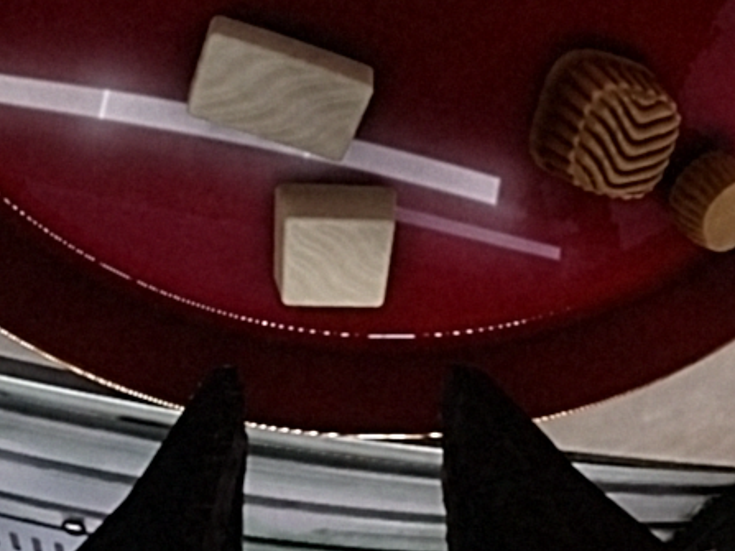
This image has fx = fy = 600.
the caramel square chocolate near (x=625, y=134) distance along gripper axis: 4.1 centimetres
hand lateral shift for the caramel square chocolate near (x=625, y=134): Right: 6.0 centimetres
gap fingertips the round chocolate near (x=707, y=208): 10.0 centimetres
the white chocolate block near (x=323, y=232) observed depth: 12.7 centimetres
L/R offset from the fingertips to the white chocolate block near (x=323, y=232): Left: 0.2 centimetres
